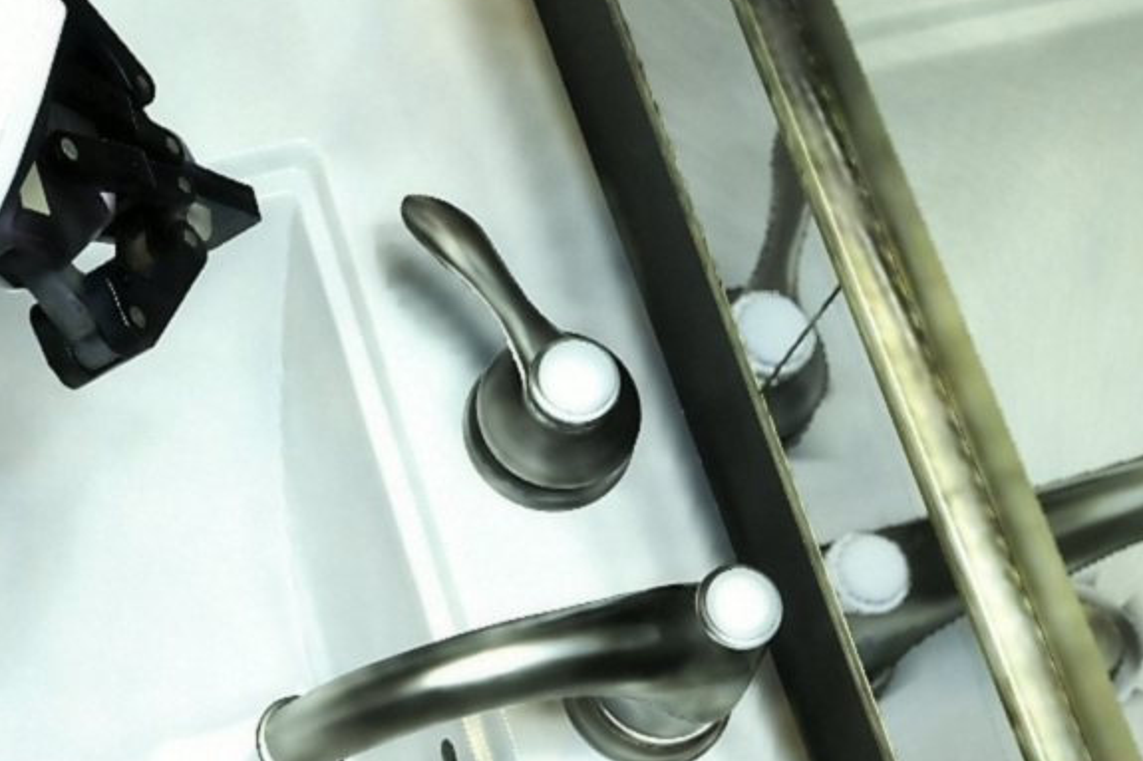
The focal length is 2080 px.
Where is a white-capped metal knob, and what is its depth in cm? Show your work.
Position in the image: (720, 597)
Edge pixels: (695, 607), (782, 607)
Span in the image = 782 - 695 = 87 px
True span ≈ 2.8 cm
Depth = focal length · true span / span in the image = 2080 · 2.8 / 87 = 66.9 cm
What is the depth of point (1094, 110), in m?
0.454
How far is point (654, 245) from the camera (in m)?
0.770
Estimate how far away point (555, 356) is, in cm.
71.4
